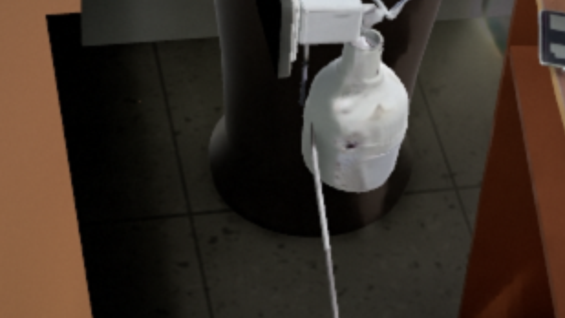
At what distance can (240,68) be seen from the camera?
219.7 cm

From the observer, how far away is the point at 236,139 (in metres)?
2.304

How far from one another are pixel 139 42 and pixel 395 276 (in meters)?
0.508

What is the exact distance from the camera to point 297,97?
2.178 m

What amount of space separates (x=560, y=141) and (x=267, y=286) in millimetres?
581

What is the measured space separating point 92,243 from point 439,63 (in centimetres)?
55.3

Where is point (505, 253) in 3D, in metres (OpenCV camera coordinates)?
(0.240, 0.102, 2.094)

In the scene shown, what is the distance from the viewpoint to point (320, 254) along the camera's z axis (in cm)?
231.1

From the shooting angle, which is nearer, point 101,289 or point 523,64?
point 523,64

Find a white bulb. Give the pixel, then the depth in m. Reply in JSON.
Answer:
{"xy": [346, 119], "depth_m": 1.349}

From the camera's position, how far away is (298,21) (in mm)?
1307

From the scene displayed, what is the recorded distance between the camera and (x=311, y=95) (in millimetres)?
1369

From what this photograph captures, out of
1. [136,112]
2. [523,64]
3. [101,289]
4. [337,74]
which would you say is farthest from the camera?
[136,112]

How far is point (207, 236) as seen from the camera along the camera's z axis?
2322mm

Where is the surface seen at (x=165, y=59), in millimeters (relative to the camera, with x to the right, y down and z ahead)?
(-152, -130, 2540)

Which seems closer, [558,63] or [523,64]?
[558,63]

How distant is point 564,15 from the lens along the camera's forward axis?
146.5cm

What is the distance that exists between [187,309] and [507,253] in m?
0.386
